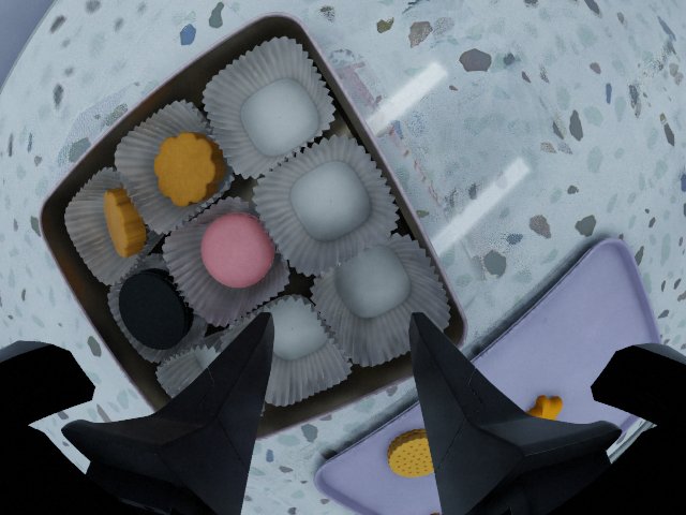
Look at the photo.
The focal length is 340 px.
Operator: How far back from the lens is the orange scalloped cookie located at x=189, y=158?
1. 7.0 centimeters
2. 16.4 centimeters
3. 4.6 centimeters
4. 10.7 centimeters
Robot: 2.
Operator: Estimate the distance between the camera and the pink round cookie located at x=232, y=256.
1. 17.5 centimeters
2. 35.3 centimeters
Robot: 1.
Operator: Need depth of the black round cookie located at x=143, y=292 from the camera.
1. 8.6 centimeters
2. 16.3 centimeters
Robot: 2.
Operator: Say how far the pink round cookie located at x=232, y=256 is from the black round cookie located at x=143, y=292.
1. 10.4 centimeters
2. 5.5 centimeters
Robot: 2.
